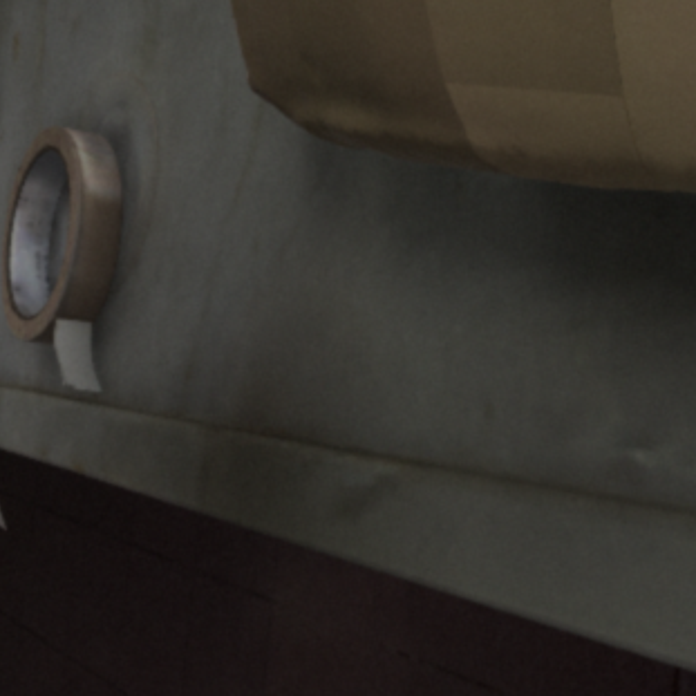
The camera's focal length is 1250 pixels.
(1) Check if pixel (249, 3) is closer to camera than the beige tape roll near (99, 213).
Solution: yes
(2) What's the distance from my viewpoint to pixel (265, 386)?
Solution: about 0.420m
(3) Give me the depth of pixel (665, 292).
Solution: about 0.276m
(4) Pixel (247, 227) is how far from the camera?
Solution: about 0.441m
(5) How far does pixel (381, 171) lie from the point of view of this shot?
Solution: about 0.374m
